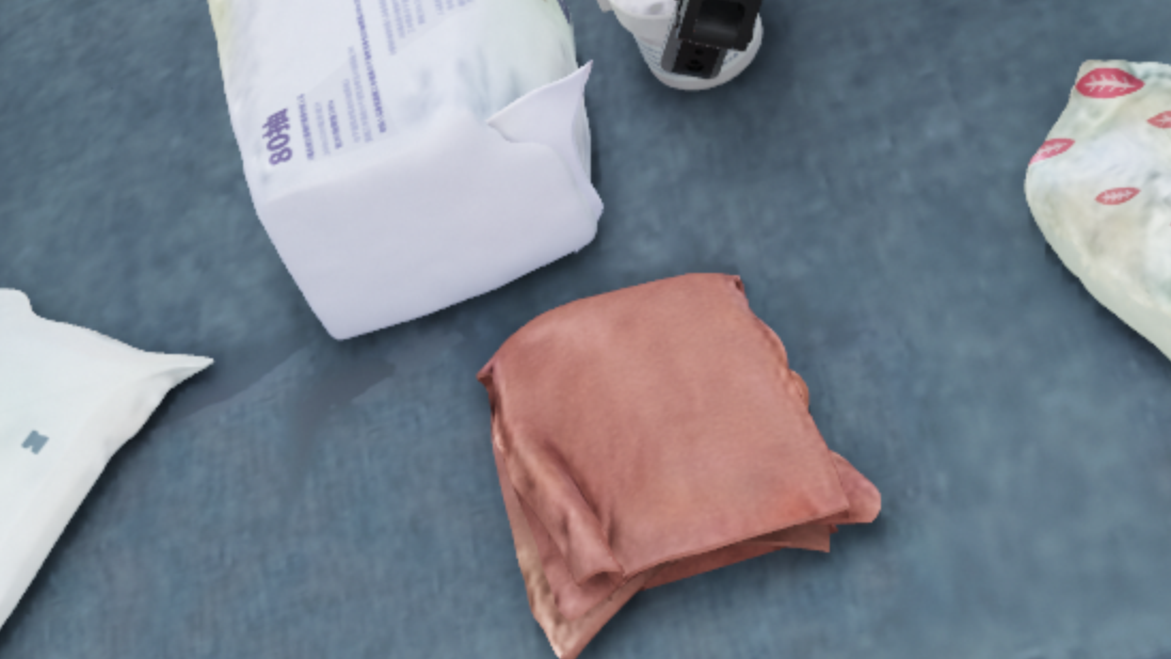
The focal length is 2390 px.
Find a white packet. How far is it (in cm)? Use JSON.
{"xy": [11, 378], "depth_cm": 90.3}
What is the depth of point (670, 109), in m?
0.916
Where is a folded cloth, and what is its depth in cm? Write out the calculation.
Location: (672, 465)
Edge pixels: (507, 509), (803, 381)
Apparent span = √((803 − 507)² + (509 − 381)²) = 322 px
Real span ≈ 11.2 cm
Distance from the camera = focal length × real span / apparent span = 2390 × 11.2 / 322 = 83.1 cm
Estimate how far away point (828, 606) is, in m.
0.774
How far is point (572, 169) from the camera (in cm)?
85.2
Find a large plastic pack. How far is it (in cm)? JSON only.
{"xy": [410, 94], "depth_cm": 82.2}
